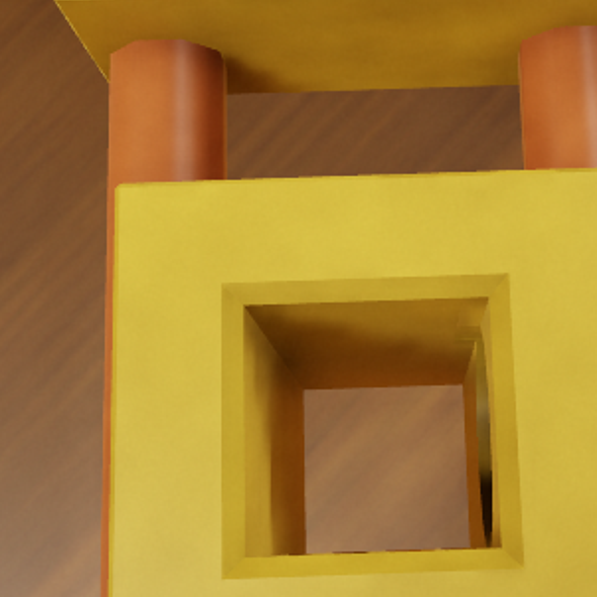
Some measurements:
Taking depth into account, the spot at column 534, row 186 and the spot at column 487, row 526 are 0.024 m apart.
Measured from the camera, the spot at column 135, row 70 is 0.095 m away.
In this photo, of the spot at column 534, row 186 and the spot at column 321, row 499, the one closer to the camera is the spot at column 534, row 186.
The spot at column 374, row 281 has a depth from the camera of 0.064 m.
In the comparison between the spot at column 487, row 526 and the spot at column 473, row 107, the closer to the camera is the spot at column 487, row 526.
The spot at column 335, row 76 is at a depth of 0.103 m.
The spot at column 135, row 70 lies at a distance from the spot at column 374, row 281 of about 0.039 m.
